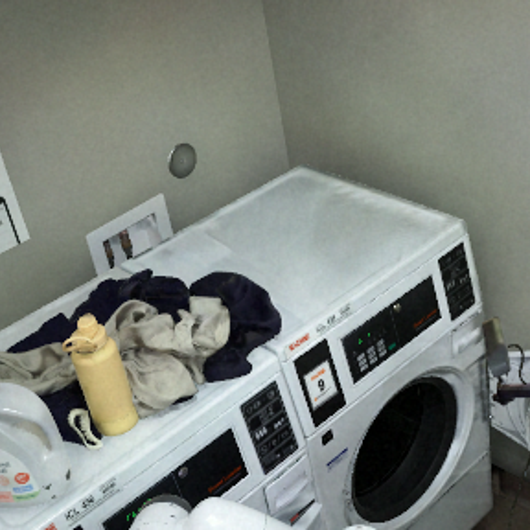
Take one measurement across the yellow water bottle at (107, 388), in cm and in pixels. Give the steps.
Physical span: about 9.0 cm
Endpoints: (85, 396), (128, 381)
Span in pixels = sqrt((128 - 85)^2 + (396 - 381)^2) = 46 px
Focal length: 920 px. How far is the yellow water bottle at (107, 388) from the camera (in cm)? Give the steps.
Distance = focal length * physical span / span in pixels = 920 * 9.0 / 46 = 180.0 cm
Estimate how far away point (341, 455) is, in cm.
229.8
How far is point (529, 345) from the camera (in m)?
2.70
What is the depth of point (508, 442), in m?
2.98
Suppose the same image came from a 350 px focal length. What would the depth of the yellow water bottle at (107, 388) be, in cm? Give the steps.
Distance = focal length * physical span / span in pixels = 350 * 9.0 / 46 = 68.5 cm
